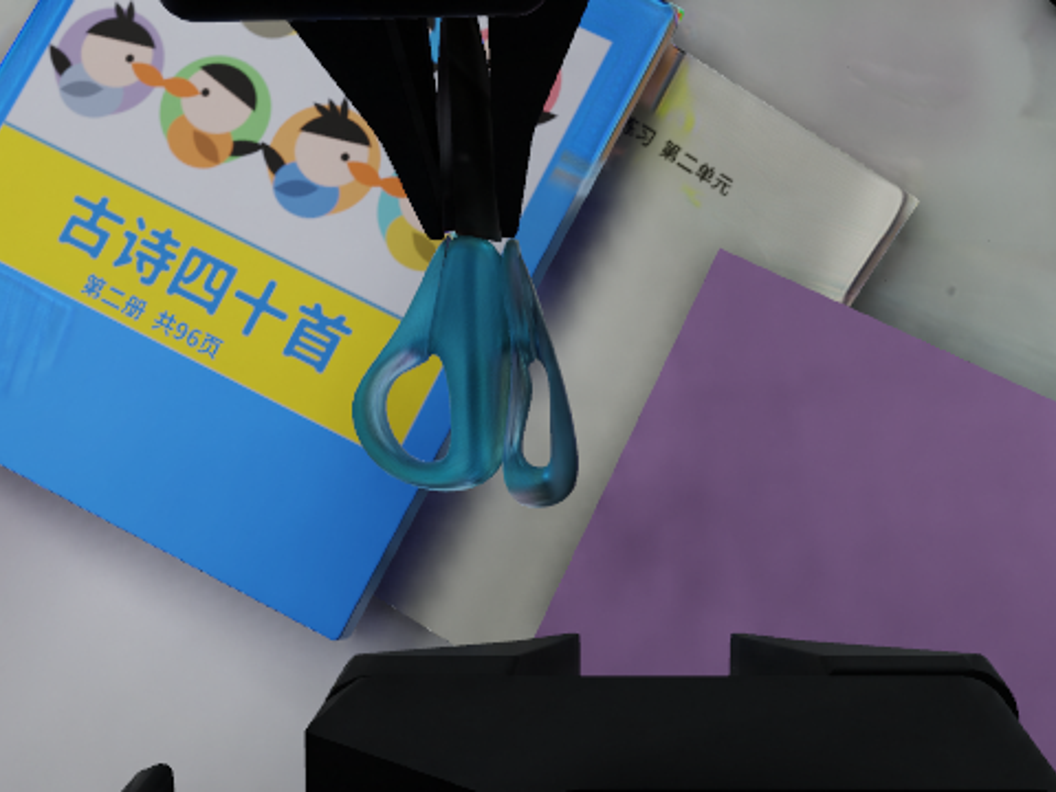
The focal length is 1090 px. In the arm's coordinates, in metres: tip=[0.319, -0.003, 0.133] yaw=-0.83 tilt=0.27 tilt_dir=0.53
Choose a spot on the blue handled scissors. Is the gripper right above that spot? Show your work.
Blue handled scissors: at (482, 344)
Spot straight below the gripper: (621, 593)
Offset right in the image ≈ -0.034 m
Offset up in the image ≈ 0.062 m
Image right, in the arm's axes = (cos(yaw), sin(yaw)) = (cos(-0.83), sin(-0.83)) = (0.675, -0.738)
Image up, in the arm's axes = (-sin(yaw), cos(yaw)) = (0.738, 0.675)
Move = offset right × image right + offset up × image up = -0.034 × (0.675, -0.738) + 0.062 × (0.738, 0.675) = (0.023, 0.067) m
New position = tip + move = (0.319, -0.003) + (0.023, 0.067) = (0.342, 0.064) m
Distance to move = √(0.023² + 0.067²) = 0.071 m
Lined up (within 0.02 m)? 0.071 ≥ 0.02, so no
